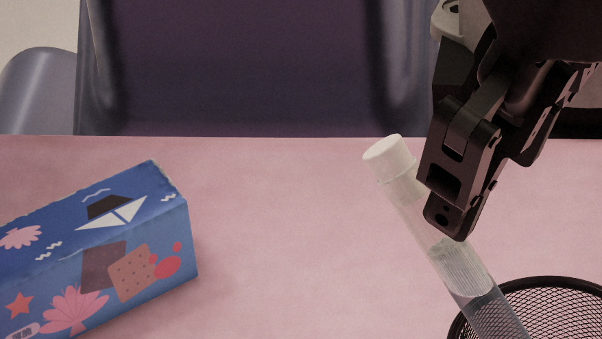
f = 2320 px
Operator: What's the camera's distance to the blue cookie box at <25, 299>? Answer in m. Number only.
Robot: 1.17
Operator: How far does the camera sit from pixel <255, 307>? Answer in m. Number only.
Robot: 1.21
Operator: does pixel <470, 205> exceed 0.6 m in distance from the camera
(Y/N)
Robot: Y
